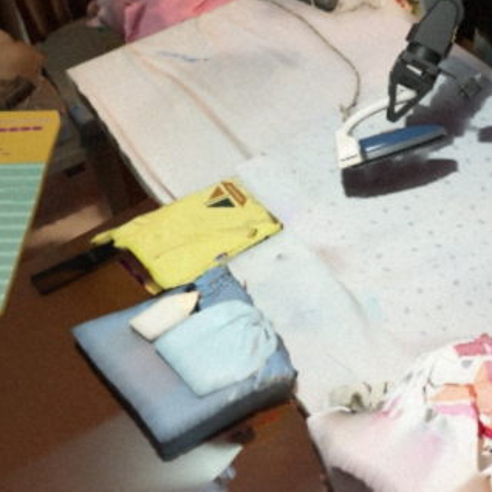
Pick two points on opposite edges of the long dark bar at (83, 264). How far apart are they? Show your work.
Physical size ≈ 14.2 cm
Opposite edges: (34, 287), (123, 247)
Size in pixels = √((123 − 34)² + (287 − 247)²) = 98 px
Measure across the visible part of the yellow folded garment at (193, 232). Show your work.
Physical size ≈ 20.8 cm
Opposite edges: (141, 262), (255, 198)
Size in pixels = √((255 − 141)² + (262 − 198)²) = 131 px
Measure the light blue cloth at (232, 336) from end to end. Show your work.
Physical size ≈ 14.0 cm
Opposite edges: (179, 375), (264, 314)
Size in pixels = √((264 − 179)² + (375 − 314)²) = 105 px
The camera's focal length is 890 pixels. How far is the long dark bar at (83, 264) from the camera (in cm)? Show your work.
Distance = focal length × physical size ÷ size in pixels = 890 × 14.2 ÷ 98 = 129.0 cm
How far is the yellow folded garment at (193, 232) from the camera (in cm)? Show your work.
Distance = focal length × physical size ÷ size in pixels = 890 × 20.8 ÷ 131 = 141.3 cm
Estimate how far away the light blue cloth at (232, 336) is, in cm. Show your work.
Distance = focal length × physical size ÷ size in pixels = 890 × 14.0 ÷ 105 = 118.7 cm
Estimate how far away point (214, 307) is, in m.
1.21
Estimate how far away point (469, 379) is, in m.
1.04
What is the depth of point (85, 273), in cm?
134.4
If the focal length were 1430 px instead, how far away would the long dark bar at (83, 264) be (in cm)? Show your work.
Distance = focal length × physical size ÷ size in pixels = 1430 × 14.2 ÷ 98 = 207.2 cm
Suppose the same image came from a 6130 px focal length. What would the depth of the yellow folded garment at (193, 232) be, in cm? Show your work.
Distance = focal length × physical size ÷ size in pixels = 6130 × 20.8 ÷ 131 = 973.3 cm
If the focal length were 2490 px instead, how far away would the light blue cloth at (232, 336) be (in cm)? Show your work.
Distance = focal length × physical size ÷ size in pixels = 2490 × 14.0 ÷ 105 = 332.0 cm
